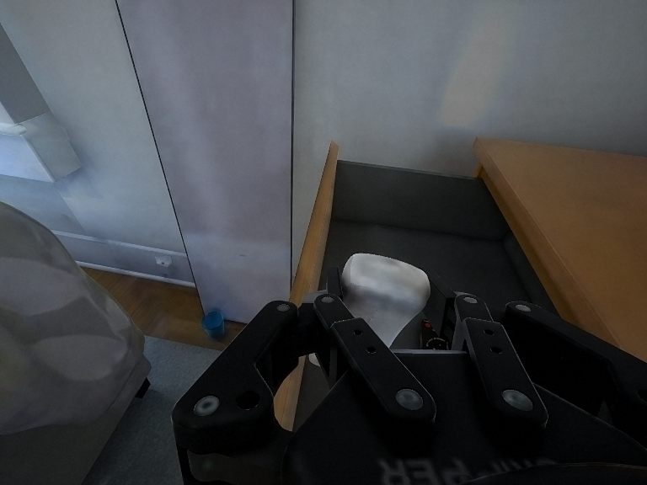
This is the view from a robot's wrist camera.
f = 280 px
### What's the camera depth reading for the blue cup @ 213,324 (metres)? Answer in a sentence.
In camera coordinates, the blue cup @ 213,324 has a depth of 1.048 metres.

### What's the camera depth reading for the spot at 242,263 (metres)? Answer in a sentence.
In camera coordinates, the spot at 242,263 has a depth of 0.879 metres.

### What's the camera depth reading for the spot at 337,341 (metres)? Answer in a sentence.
In camera coordinates, the spot at 337,341 has a depth of 0.092 metres.

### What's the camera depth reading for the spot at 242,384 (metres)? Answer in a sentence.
In camera coordinates, the spot at 242,384 has a depth of 0.075 metres.

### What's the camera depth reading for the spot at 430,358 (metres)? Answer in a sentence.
In camera coordinates, the spot at 430,358 has a depth of 0.088 metres.

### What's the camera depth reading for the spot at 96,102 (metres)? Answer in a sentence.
In camera coordinates, the spot at 96,102 has a depth of 0.727 metres.

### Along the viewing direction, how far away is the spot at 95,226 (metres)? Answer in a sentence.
Relative to the camera, the spot at 95,226 sits at a depth of 1.074 metres.

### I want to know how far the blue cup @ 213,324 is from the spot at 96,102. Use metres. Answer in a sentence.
A string stretched from the blue cup @ 213,324 to the spot at 96,102 would measure 0.763 metres.

